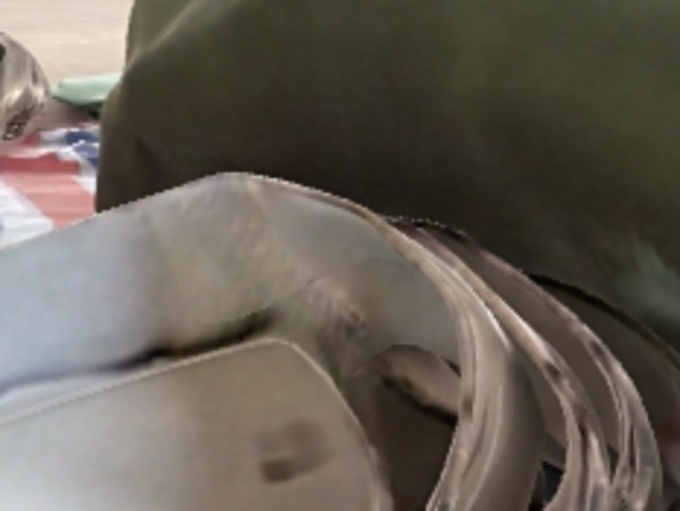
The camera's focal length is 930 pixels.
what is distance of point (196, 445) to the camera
approx. 0.291 m

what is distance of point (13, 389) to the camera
approx. 0.297 m

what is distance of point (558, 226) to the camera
approx. 0.310 m

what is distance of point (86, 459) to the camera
approx. 0.281 m

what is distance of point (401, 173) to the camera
approx. 0.357 m

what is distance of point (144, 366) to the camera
approx. 0.314 m

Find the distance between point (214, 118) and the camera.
approx. 0.425 m

